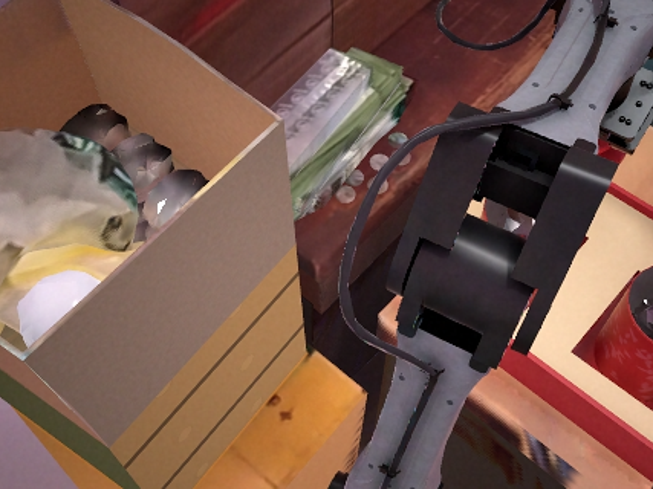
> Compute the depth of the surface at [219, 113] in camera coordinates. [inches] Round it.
26 inches
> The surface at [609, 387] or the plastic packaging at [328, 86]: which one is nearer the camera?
The surface at [609, 387]
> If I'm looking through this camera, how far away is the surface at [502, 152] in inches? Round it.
18 inches
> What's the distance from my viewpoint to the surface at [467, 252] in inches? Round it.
18 inches
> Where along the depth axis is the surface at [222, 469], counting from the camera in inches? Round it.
35 inches
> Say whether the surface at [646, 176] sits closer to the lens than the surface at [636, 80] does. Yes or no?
No
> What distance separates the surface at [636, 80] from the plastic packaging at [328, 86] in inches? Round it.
14 inches
